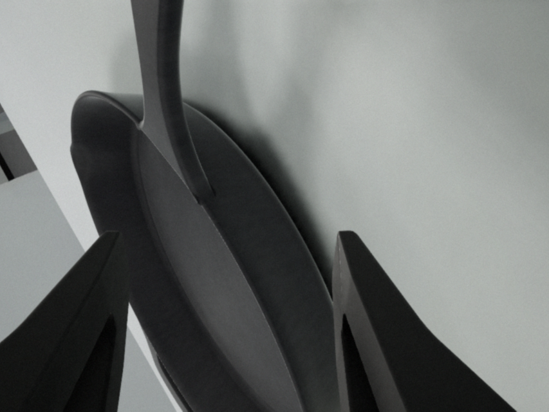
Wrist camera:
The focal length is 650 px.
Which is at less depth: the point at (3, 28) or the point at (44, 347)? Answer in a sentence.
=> Looking at the point at (3, 28) and the point at (44, 347), what sits nearer the lens is the point at (44, 347).
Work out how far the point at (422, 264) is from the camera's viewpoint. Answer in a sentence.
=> The depth of the point at (422, 264) is 0.193 m.
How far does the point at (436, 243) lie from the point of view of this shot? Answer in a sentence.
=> The point at (436, 243) sits 0.183 m from the camera.
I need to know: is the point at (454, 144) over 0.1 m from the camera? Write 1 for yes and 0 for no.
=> 1
